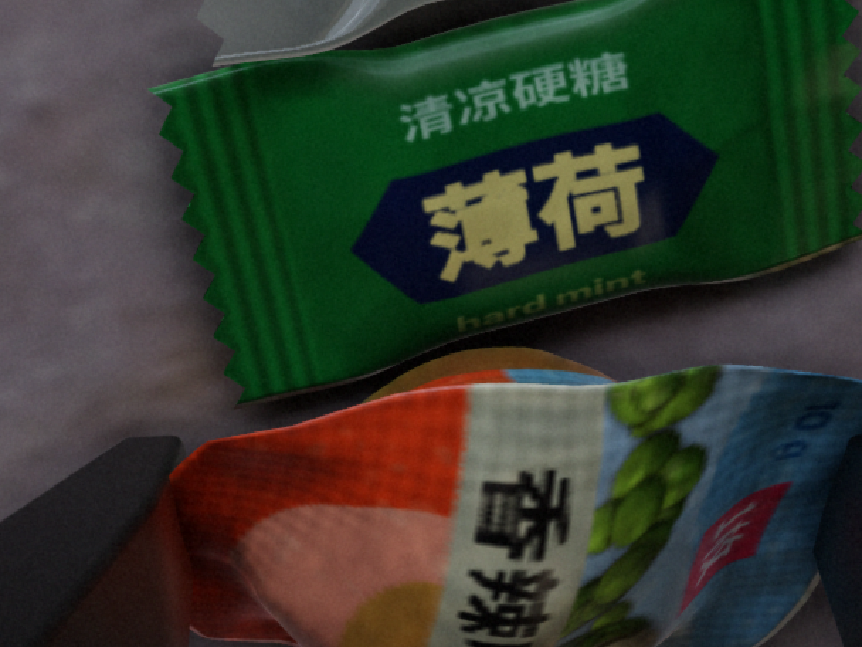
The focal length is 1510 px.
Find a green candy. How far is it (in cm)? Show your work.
Location: (583, 173)
Edges: (198, 245), (860, 90)
Size in pixels = sqrt((860 - 198)^2 + (245 - 90)^2) = 680 px
Physical size: about 4.7 cm
Distance from the camera = focal length * physical size / size in pixels = 1510 * 4.7 / 680 = 10.4 cm
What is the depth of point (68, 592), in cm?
7.6
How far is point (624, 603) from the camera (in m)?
0.098
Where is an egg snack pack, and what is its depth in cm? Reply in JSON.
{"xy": [447, 593], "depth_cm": 9.3}
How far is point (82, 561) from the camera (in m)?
0.081
